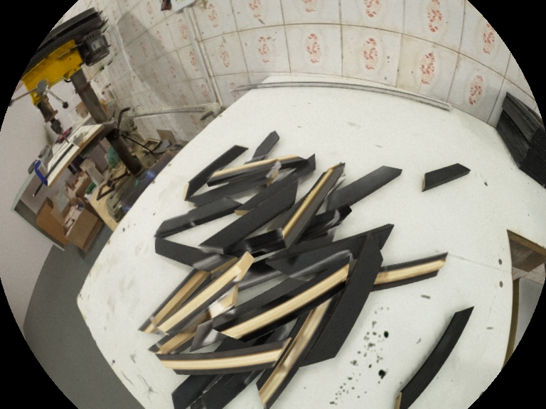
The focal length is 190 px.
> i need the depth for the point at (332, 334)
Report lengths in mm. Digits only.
117
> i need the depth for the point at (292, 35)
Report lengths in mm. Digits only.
381
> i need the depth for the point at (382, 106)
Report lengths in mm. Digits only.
316
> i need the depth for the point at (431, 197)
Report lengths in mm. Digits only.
183
